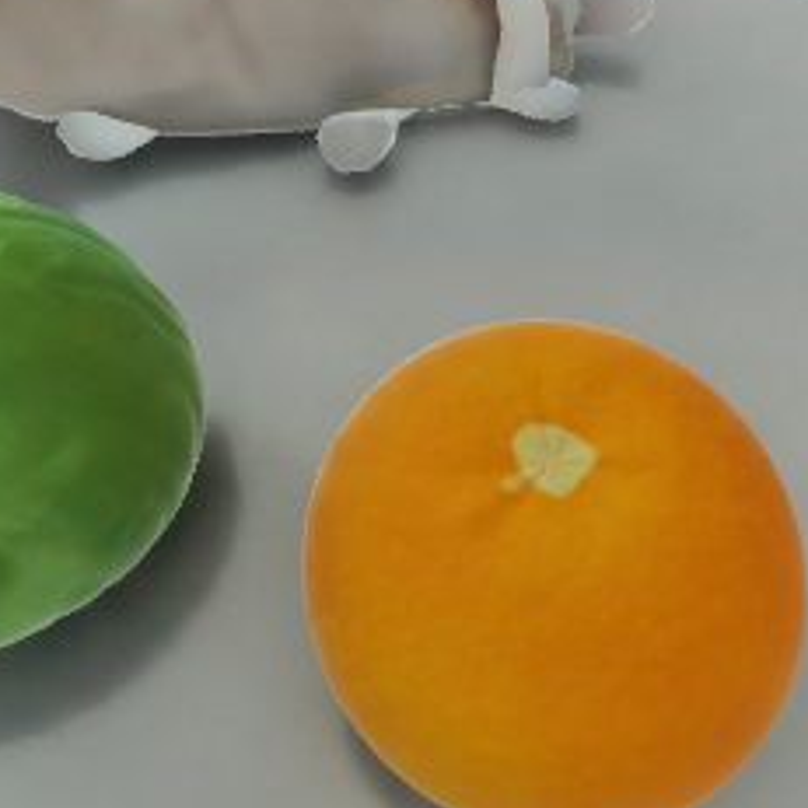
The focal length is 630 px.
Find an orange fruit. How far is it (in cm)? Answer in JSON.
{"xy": [634, 627], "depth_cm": 6.5}
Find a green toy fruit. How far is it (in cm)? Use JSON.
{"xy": [8, 477], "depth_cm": 8.1}
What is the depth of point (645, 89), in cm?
24.3
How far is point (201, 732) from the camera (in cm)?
10.9
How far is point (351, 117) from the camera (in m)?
0.194
